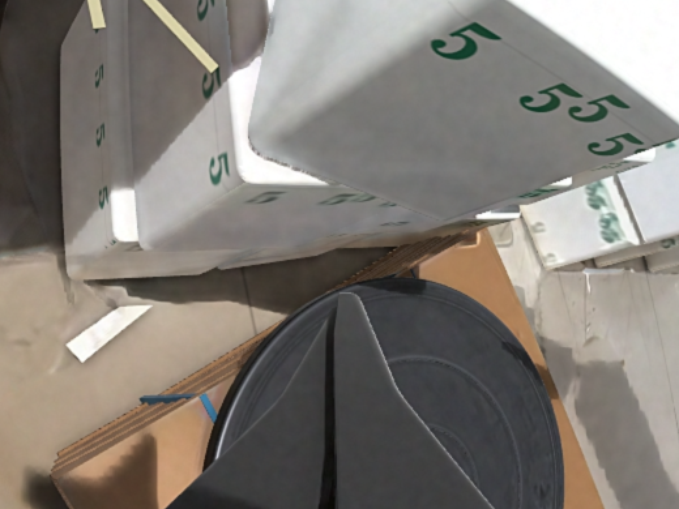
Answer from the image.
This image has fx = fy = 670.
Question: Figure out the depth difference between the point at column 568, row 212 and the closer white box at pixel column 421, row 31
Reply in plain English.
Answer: The point at column 568, row 212 is more remote from the camera than the white box at pixel column 421, row 31 by 69.3 centimetres.

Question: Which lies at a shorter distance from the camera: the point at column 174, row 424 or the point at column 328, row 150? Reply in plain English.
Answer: Comparing how far the point at column 174, row 424 and the point at column 328, row 150 are from the camera, the nearer is the point at column 328, row 150.

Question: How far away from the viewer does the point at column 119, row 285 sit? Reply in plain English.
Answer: The point at column 119, row 285 is at a depth of 63.8 centimetres.

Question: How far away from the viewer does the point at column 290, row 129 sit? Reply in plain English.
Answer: The camera sees the point at column 290, row 129 at a depth of 31.2 centimetres.

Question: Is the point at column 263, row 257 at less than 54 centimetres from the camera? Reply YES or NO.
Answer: NO

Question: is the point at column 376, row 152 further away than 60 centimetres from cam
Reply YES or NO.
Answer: NO

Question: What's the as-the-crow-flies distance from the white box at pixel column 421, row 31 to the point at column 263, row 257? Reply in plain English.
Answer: The vector from the white box at pixel column 421, row 31 to the point at column 263, row 257 has a length of 46.2 centimetres.

